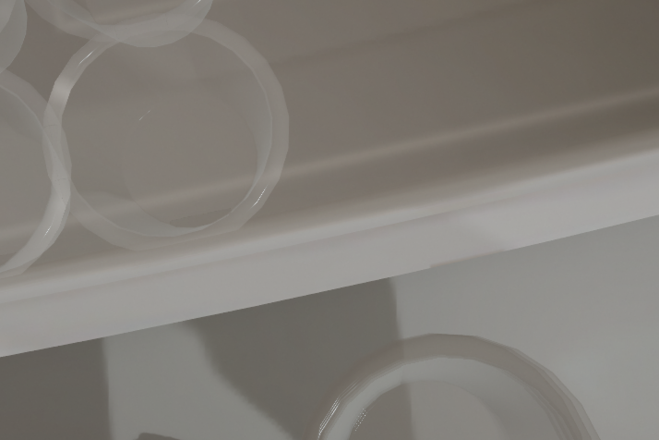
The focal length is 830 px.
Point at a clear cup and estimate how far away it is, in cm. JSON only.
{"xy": [177, 133], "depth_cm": 18.2}
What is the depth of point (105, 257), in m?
0.150
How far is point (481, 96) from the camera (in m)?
0.185
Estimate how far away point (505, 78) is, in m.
0.186
